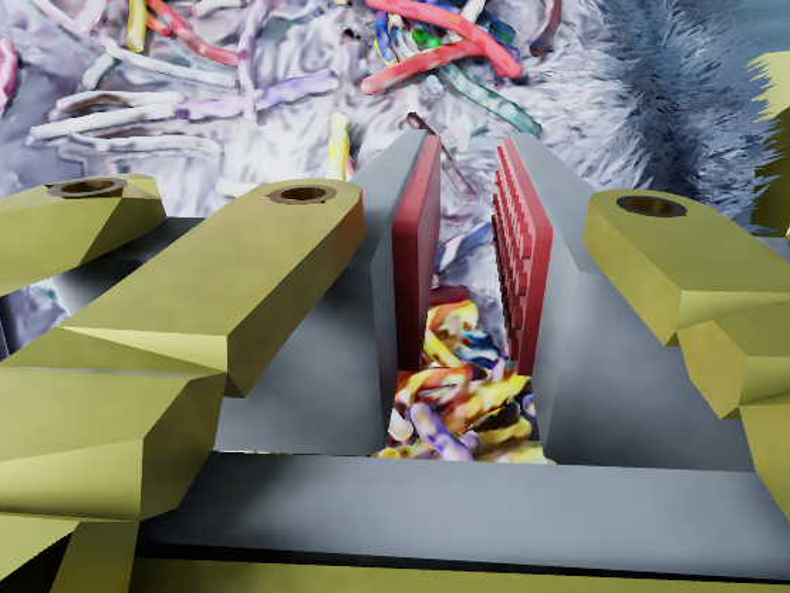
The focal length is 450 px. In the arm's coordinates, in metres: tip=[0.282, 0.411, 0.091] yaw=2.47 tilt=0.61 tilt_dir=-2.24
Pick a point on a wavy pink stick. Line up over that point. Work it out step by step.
Wavy pink stick: pixel (6, 74)
Where the gripper would land: (462, 263)
Error right in the picture ≈ -0.212 m
Error up in the picture ≈ 0.080 m
Picture right, in the arm's axes = (cos(yaw), sin(yaw)) = (cos(2.47), sin(2.47)) = (-0.783, 0.622)
Picture up, in the arm's axes = (-sin(yaw), cos(yaw)) = (-0.622, -0.783)
Move = error right × picture right + error up × picture up = -0.212 × (-0.783, 0.622) + 0.080 × (-0.622, -0.783) = (0.116, -0.195) m
Target = tip + move = (0.282, 0.411) + (0.116, -0.195) = (0.398, 0.216) m
Distance to move = √(0.116² + (-0.195)²) = 0.227 m
Lined up before the move (within 0.02 m)? 0.227 ≥ 0.02, so no
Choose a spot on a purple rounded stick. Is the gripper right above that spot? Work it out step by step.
Purple rounded stick: pixel (446, 441)
Where the gripper would land: (462, 263)
Error right in the picture ≈ -0.004 m
Error up in the picture ≈ -0.071 m
Picture right, in the arm's axes = (cos(yaw), sin(yaw)) = (cos(2.47), sin(2.47)) = (-0.783, 0.622)
Picture up, in the arm's axes = (-sin(yaw), cos(yaw)) = (-0.622, -0.783)
Move = error right × picture right + error up × picture up = -0.004 × (-0.783, 0.622) + (-0.071) × (-0.622, -0.783) = (0.047, 0.053) m
Target = tip + move = (0.282, 0.411) + (0.047, 0.053) = (0.329, 0.464) m
Distance to move = √(0.047² + 0.053²) = 0.071 m
Lined up (within 0.02 m)? 0.071 ≥ 0.02, so no
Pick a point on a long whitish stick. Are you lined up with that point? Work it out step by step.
Long whitish stick: pixel (147, 144)
Where the gripper would land: (462, 263)
Error right in the picture ≈ -0.144 m
Error up in the picture ≈ 0.049 m
Picture right, in the arm's axes = (cos(yaw), sin(yaw)) = (cos(2.47), sin(2.47)) = (-0.783, 0.622)
Picture up, in the arm's axes = (-sin(yaw), cos(yaw)) = (-0.622, -0.783)
Move = error right × picture right + error up × picture up = -0.144 × (-0.783, 0.622) + 0.049 × (-0.622, -0.783) = (0.082, -0.128) m
Target = tip + move = (0.282, 0.411) + (0.082, -0.128) = (0.364, 0.283) m
Distance to move = √(0.082² + (-0.128)²) = 0.152 m
Lined up (within 0.02 m)? 0.152 ≥ 0.02, so no
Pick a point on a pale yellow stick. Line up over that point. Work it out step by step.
Pale yellow stick: pixel (341, 120)
Where the gripper would land: (462, 263)
Error right in the picture ≈ -0.054 m
Error up in the picture ≈ 0.058 m
Picture right, in the arm's axes = (cos(yaw), sin(yaw)) = (cos(2.47), sin(2.47)) = (-0.783, 0.622)
Picture up, in the arm's axes = (-sin(yaw), cos(yaw)) = (-0.622, -0.783)
Move = error right × picture right + error up × picture up = -0.054 × (-0.783, 0.622) + 0.058 × (-0.622, -0.783) = (0.006, -0.079) m
Target = tip + move = (0.282, 0.411) + (0.006, -0.079) = (0.288, 0.332) m
Distance to move = √(0.006² + (-0.079)²) = 0.079 m
Lined up before the move (within 0.02 m)? 0.079 ≥ 0.02, so no
